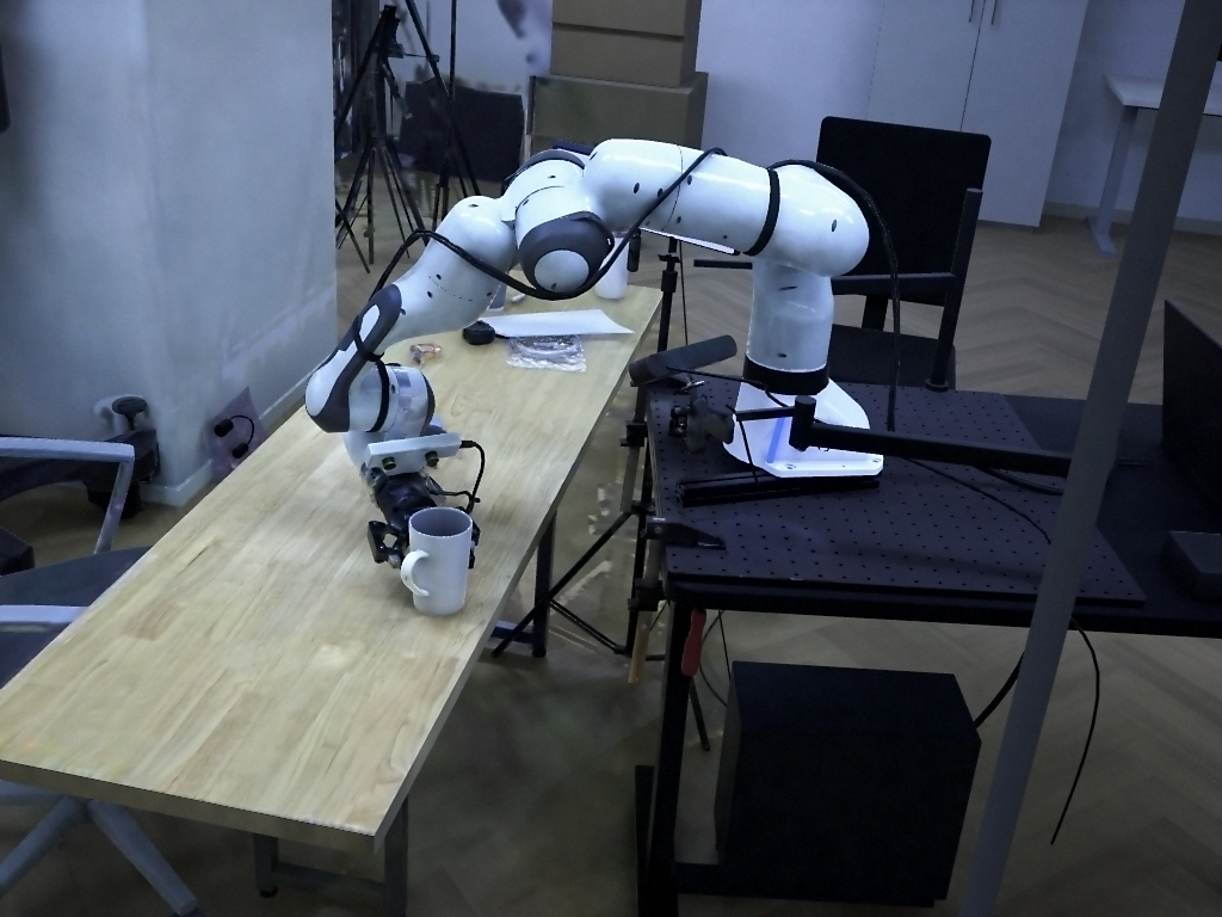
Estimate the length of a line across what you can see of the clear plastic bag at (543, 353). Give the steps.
Physical size ≈ 15.6 cm
Edge pixels: (508, 353), (584, 353)
Apparent size = 584 − 508 = 76 px
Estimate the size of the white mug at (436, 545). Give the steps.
Physical size ≈ 14.6 cm
Edge pixels: (429, 614), (441, 507)
Apparent size = √((441 − 429)² + (614 − 507)²) = 108 px
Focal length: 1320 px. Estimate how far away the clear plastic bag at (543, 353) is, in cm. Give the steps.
Distance = focal length × physical size ÷ apparent size = 1320 × 15.6 ÷ 76 = 270.9 cm
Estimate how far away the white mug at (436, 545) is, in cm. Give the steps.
Distance = focal length × physical size ÷ apparent size = 1320 × 14.6 ÷ 108 = 178.4 cm
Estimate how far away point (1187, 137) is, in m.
0.075
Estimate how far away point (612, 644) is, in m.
2.855
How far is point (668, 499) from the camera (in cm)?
178.3
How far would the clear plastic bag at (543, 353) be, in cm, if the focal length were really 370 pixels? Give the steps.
Distance = focal length × physical size ÷ apparent size = 370 × 15.6 ÷ 76 = 75.9 cm
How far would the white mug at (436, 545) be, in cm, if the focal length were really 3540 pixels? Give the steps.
Distance = focal length × physical size ÷ apparent size = 3540 × 14.6 ÷ 108 = 478.6 cm
